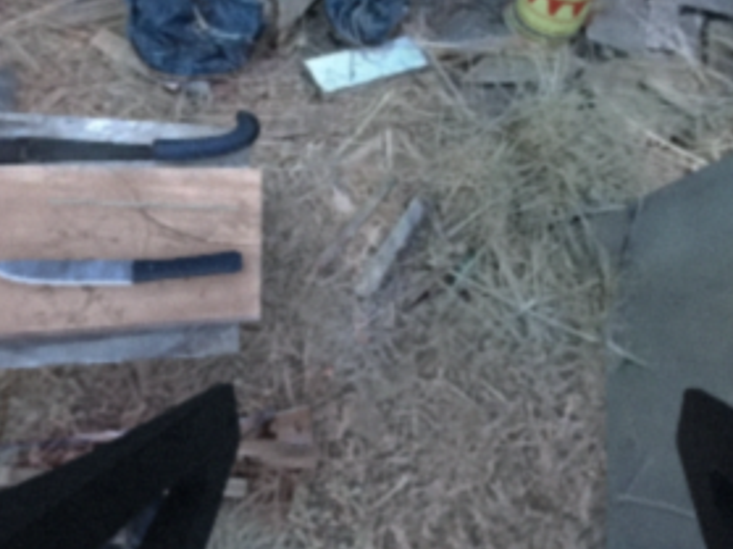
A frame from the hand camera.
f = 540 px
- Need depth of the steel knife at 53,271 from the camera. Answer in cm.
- 65.6 centimetres
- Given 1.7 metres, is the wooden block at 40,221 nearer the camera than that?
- yes
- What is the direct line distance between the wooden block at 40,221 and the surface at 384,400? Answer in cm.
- 49.0 centimetres
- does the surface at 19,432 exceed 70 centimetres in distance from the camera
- yes
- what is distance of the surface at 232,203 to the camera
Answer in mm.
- 719 millimetres
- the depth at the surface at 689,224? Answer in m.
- 0.732 metres
